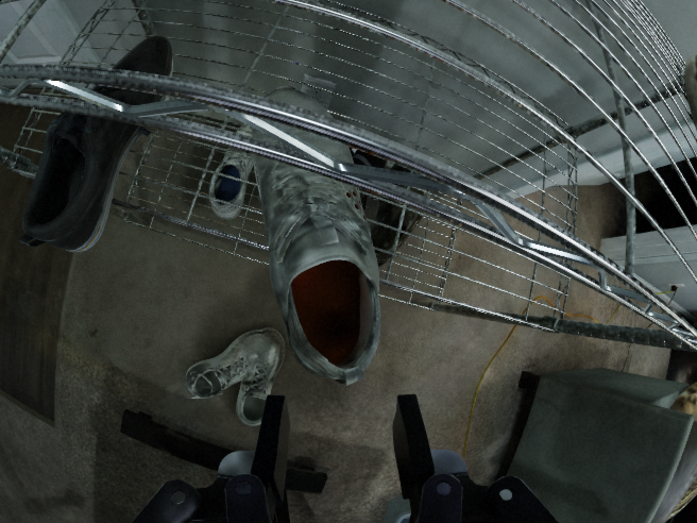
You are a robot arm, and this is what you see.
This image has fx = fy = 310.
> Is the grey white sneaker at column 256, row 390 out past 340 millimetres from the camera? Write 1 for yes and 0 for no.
1
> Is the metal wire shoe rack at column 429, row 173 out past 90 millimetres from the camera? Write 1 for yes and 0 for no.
0
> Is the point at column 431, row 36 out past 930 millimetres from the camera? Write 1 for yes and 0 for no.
0
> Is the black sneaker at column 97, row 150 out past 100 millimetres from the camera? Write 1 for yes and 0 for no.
1
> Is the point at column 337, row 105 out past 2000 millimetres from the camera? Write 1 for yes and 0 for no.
0
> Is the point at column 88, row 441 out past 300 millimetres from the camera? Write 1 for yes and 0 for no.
1
